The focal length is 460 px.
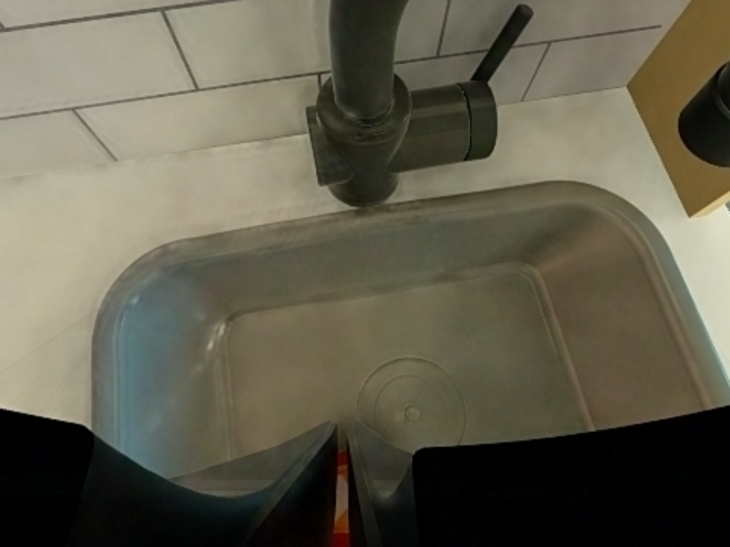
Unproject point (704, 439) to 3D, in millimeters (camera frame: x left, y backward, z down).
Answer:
(-12, -16, 6)

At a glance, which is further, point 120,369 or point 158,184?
point 158,184

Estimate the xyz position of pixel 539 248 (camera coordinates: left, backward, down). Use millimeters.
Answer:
(-91, -241, -13)

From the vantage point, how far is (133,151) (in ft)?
0.671

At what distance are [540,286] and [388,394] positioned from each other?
0.104m

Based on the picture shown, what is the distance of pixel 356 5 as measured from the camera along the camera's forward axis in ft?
0.372

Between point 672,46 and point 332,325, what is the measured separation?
0.658ft

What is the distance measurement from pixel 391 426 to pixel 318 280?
0.082 metres

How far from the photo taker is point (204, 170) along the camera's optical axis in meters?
0.208

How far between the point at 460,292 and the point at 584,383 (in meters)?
0.077

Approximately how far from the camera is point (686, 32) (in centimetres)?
18.9

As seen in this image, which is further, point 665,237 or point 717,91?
point 665,237

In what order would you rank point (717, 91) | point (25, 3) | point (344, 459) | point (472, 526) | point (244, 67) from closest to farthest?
1. point (472, 526)
2. point (717, 91)
3. point (25, 3)
4. point (244, 67)
5. point (344, 459)

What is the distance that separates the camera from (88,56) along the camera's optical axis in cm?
15.6

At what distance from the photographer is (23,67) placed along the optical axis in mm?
155

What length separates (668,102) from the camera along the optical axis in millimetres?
204

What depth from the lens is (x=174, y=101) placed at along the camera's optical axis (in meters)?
0.182
